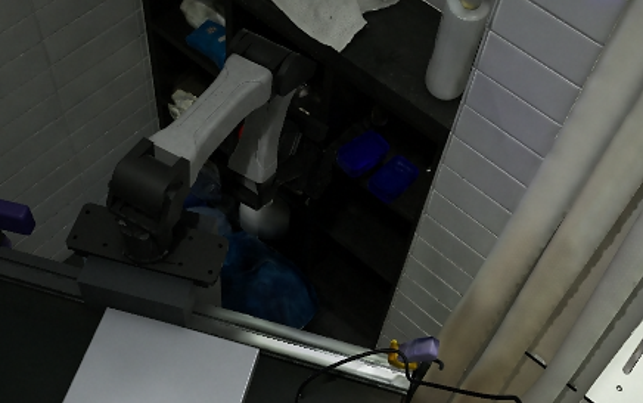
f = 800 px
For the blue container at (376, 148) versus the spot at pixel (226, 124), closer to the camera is the spot at pixel (226, 124).
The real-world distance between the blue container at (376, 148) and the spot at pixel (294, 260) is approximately 56 cm.
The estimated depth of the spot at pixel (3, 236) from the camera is 117 cm.
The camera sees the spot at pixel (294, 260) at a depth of 207 cm.
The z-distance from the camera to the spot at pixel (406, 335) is 177 cm.
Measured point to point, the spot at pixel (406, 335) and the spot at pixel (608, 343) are 50 cm apart.
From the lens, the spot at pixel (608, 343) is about 138 cm away.
